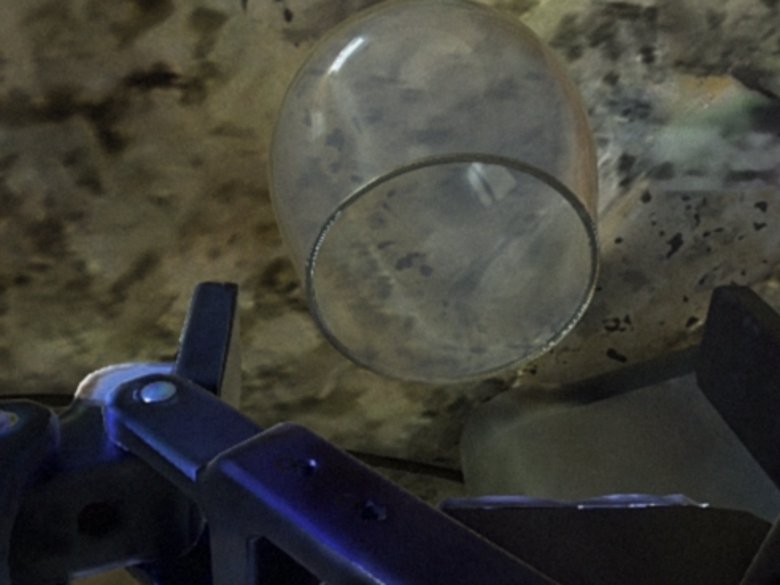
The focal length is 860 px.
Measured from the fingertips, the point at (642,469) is 15.3 cm away.
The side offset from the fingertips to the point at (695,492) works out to 9.0 cm to the right.
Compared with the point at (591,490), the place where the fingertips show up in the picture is higher.
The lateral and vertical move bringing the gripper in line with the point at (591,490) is 6.2 cm to the right and 11.1 cm down.
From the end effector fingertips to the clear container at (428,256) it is 9.5 cm.
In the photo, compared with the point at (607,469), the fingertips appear higher.
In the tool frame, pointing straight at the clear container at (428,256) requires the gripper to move down.
